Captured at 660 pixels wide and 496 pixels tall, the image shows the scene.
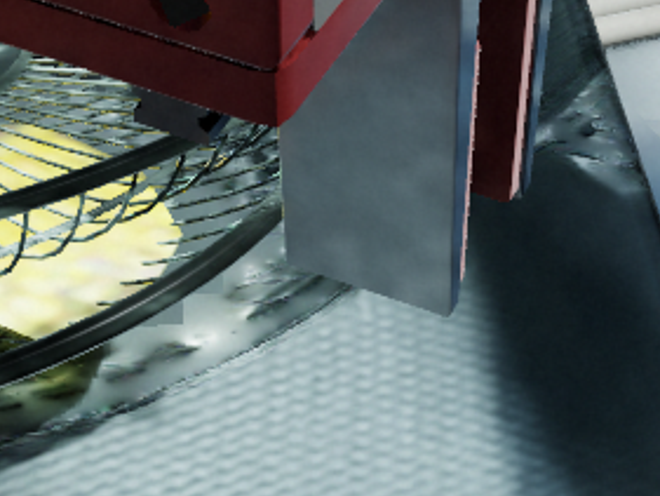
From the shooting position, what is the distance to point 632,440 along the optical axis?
15.32 inches

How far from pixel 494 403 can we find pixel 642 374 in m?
0.034

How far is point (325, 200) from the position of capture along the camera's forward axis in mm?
251

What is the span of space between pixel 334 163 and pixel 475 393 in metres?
0.164

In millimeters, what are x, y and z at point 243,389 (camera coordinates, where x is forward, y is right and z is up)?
(402, -18, -30)

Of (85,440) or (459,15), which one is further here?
(85,440)

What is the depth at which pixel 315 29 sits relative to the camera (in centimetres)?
15.2

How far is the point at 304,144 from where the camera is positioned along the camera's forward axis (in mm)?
245

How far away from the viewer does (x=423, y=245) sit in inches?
9.77

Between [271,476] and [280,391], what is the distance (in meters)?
0.025

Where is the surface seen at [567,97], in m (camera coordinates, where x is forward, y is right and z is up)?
(0.482, 0.060, 0.038)

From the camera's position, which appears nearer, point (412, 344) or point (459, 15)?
point (459, 15)

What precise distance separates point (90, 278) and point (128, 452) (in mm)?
36

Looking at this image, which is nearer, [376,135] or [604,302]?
[376,135]

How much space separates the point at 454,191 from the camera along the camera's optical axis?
0.239 metres

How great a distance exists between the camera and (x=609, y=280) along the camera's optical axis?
428 mm

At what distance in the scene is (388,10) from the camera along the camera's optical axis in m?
0.222

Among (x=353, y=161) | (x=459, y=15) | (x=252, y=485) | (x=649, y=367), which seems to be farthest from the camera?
(x=649, y=367)

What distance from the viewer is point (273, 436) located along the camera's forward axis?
15.40 inches

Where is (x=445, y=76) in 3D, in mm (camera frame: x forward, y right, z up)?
(225, 14, 20)

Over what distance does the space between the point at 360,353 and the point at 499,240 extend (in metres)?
0.050

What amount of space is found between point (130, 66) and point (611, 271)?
0.288 meters

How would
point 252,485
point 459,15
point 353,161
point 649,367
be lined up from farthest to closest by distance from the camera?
1. point 649,367
2. point 252,485
3. point 353,161
4. point 459,15
